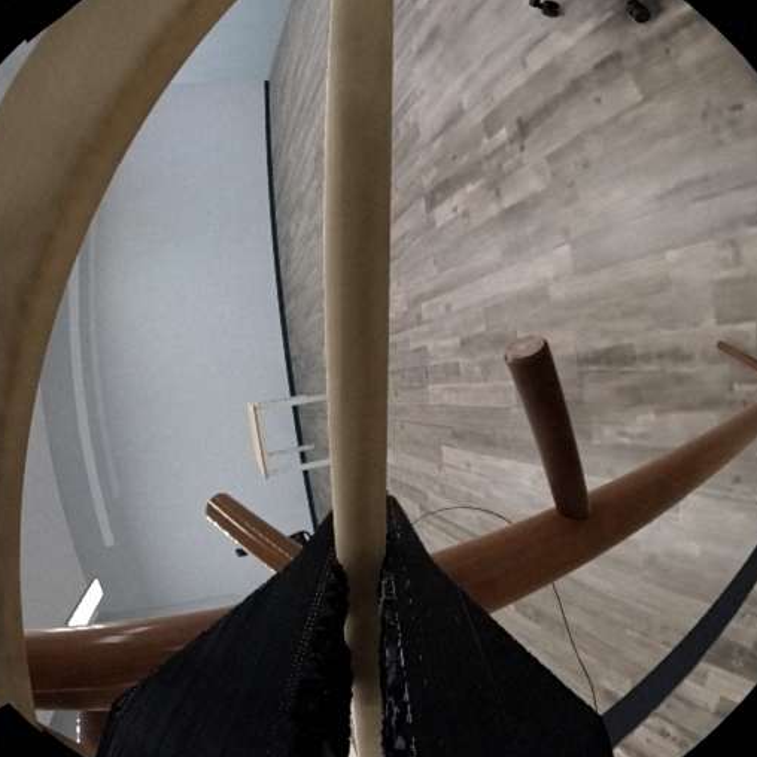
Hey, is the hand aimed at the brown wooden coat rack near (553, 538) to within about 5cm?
no
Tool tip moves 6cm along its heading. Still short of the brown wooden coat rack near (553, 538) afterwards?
no
